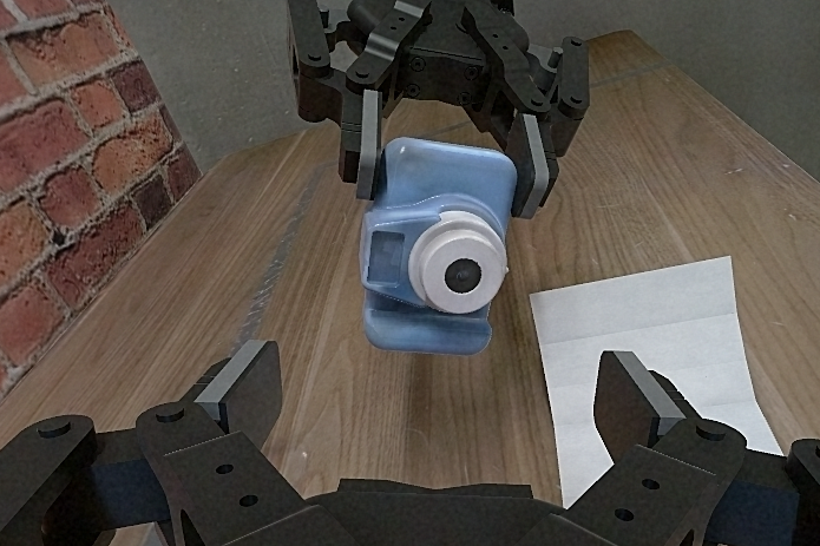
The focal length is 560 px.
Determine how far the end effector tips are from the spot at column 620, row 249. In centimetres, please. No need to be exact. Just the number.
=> 31
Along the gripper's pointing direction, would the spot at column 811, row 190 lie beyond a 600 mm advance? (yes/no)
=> no
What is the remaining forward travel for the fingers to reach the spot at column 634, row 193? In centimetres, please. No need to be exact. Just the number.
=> 36
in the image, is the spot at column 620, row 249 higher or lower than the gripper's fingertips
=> higher
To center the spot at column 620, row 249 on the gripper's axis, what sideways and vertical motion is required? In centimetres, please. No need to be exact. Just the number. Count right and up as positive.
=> (14, -3)
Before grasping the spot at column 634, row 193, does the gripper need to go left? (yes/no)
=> no
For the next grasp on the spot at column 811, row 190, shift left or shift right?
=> right
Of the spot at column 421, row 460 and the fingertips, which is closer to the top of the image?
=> the fingertips
